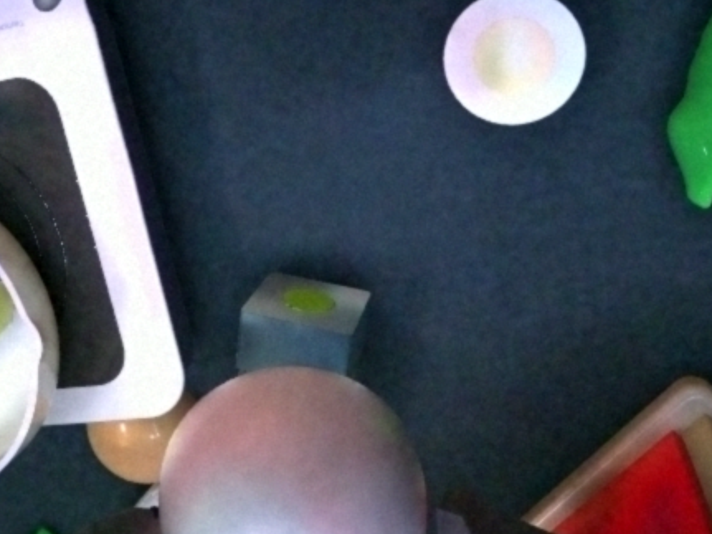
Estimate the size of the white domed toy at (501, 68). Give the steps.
True size: about 3.9 cm
Endpoints: (464, 107), (564, 6)
Size in pixels = sqrt((564 - 464)^2 + (107 - 6)^2) = 142 px
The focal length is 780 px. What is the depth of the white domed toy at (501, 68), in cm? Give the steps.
Distance from the camera = focal length * true size / size in pixels = 780 * 3.9 / 142 = 21.4 cm
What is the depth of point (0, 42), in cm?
26.2
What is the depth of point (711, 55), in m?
0.211
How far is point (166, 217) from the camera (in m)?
0.298
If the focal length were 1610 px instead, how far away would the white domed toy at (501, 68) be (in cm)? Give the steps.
Distance from the camera = focal length * true size / size in pixels = 1610 * 3.9 / 142 = 44.2 cm
